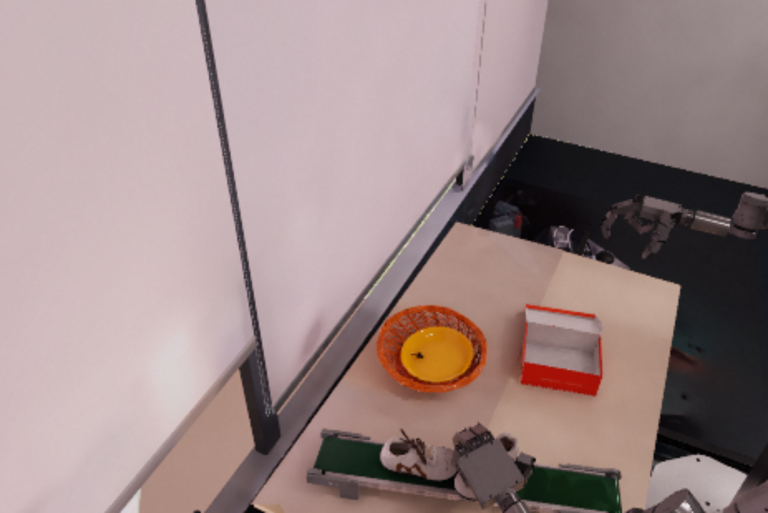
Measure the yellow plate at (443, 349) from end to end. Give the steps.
Real size ≈ 20.4 cm
Opposite edges: (399, 354), (474, 354)
Size in pixels = 474 - 399 = 75 px
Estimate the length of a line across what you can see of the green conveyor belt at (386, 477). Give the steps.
Real size ≈ 31.5 cm
Opposite edges: (317, 454), (452, 499)
Size in pixels = √((452 - 317)² + (499 - 454)²) = 142 px
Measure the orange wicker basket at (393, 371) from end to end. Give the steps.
Real size ≈ 29.7 cm
Opposite edges: (376, 348), (487, 348)
Size in pixels = 487 - 376 = 111 px
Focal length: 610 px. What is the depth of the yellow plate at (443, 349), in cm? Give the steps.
Distance = focal length · real size / size in pixels = 610 · 20.4 / 75 = 165.9 cm
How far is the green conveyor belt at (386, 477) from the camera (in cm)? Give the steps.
Distance = focal length · real size / size in pixels = 610 · 31.5 / 142 = 135.3 cm
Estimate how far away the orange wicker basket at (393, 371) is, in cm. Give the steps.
Distance = focal length · real size / size in pixels = 610 · 29.7 / 111 = 163.2 cm
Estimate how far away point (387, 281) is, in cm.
249.8
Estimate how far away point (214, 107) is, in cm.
119.3
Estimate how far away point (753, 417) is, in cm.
252.7
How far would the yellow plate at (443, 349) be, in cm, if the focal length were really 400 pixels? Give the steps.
Distance = focal length · real size / size in pixels = 400 · 20.4 / 75 = 108.8 cm
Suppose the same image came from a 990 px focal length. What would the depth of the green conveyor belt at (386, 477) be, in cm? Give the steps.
Distance = focal length · real size / size in pixels = 990 · 31.5 / 142 = 219.6 cm
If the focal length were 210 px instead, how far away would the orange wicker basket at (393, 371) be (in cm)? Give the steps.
Distance = focal length · real size / size in pixels = 210 · 29.7 / 111 = 56.2 cm
